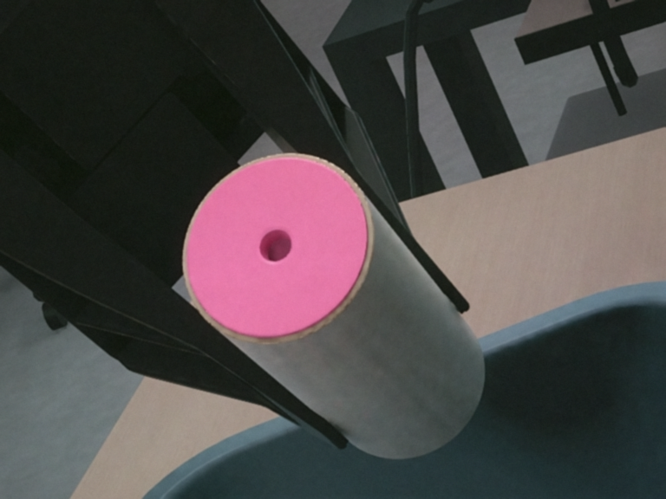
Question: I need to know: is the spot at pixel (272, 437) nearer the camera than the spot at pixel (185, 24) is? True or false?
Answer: False.

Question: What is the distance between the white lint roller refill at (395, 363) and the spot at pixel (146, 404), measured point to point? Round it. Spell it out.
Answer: Eighty-five centimetres.

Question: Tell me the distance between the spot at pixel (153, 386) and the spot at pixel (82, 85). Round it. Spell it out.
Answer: Eighty-three centimetres.

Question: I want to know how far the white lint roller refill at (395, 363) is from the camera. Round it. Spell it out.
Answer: Forty-four centimetres.

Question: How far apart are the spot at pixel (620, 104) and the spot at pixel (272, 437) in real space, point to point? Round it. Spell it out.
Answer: One hundred seven centimetres.

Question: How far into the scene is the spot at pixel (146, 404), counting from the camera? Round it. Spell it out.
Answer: One hundred twenty-seven centimetres.

